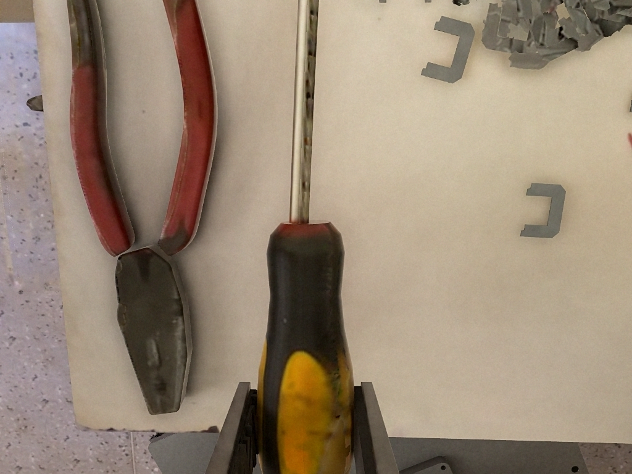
tool-frame planar gripper move to the loose grey clip at (453, 27) (meters) = 0.064 to the right and 0.137 up
lateral gap from the fingertips to the red handled pliers at (157, 341) (meters) = 0.072 to the left
the red handled pliers at (157, 341) camera range (meters) = 0.185
